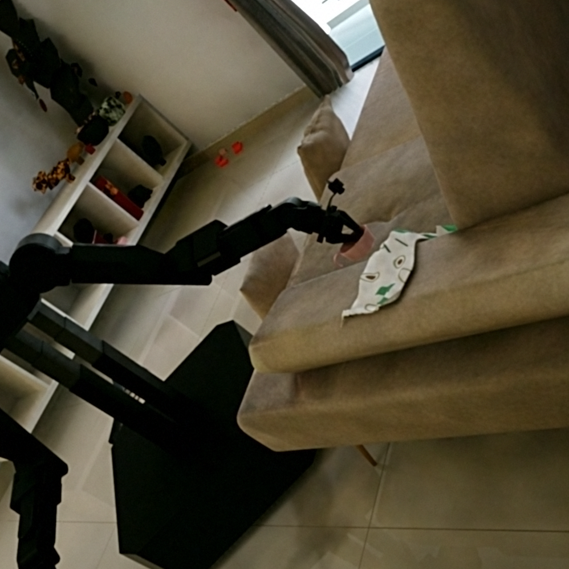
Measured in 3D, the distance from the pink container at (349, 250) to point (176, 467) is 86 centimeters.
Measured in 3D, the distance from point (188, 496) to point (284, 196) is 170 centimeters.
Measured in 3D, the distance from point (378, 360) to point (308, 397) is 19 centimeters.
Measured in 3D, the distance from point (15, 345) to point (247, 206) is 180 centimeters.
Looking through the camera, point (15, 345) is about 180 centimeters away.
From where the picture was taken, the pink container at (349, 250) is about 151 centimeters away.
